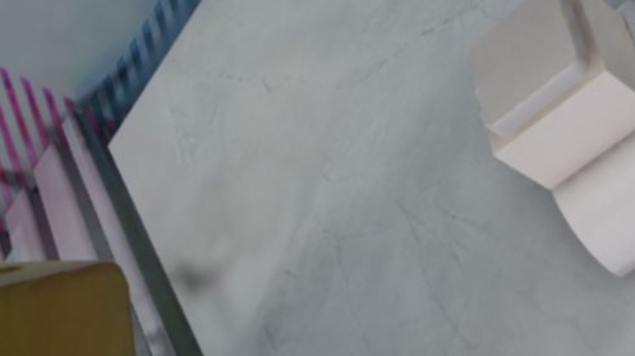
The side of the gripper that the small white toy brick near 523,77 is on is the right.
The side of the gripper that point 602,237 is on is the right.
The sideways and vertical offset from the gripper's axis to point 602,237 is 0.038 m right and 0.051 m down.
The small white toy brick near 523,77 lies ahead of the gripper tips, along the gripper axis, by 0.144 m.
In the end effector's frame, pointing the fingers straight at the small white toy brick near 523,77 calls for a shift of 0.020 m right and 0.015 m down.
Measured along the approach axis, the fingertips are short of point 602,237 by 0.142 m.
